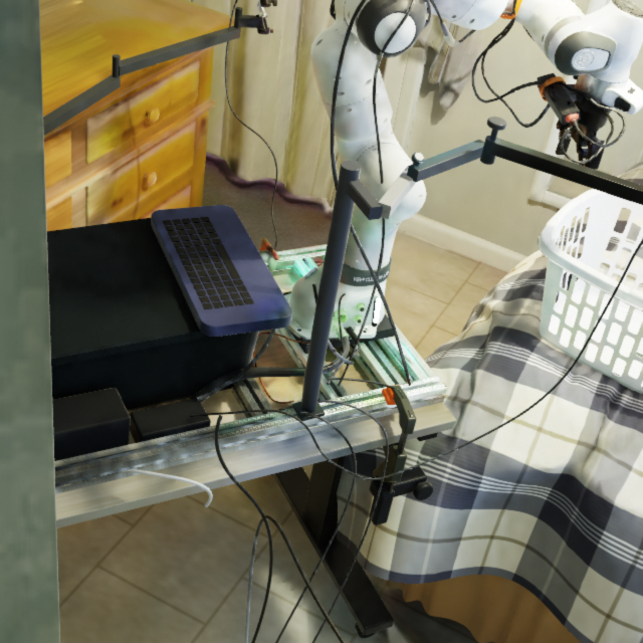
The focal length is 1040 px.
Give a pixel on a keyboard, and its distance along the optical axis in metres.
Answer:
(219, 298), 1.835 metres

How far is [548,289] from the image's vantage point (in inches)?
86.58

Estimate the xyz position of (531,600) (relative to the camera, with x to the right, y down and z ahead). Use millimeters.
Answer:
(470, 622, 2314)

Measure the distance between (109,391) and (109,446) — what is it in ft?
0.311

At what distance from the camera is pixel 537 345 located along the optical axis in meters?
2.242

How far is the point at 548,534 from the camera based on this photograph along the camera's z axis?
2168mm

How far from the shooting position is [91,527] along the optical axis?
101.67 inches

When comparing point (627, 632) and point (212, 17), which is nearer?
point (627, 632)

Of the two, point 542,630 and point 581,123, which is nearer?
point 581,123

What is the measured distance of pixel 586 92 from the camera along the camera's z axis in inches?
75.57

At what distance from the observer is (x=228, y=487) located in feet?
9.017

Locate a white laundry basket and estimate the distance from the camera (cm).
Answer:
(568, 328), 220.2 cm

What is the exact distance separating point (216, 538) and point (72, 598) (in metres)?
0.384

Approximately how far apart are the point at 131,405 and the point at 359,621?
84.4cm

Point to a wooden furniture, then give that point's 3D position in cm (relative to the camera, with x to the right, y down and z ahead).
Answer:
(111, 135), at (-55.5, -49.1, 273.2)

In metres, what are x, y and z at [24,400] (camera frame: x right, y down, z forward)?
(-0.238, 0.063, 0.831)

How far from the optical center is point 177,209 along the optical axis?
6.703ft

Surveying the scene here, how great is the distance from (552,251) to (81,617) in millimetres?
1335

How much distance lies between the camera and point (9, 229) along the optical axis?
0.725m

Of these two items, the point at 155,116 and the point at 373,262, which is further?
the point at 155,116
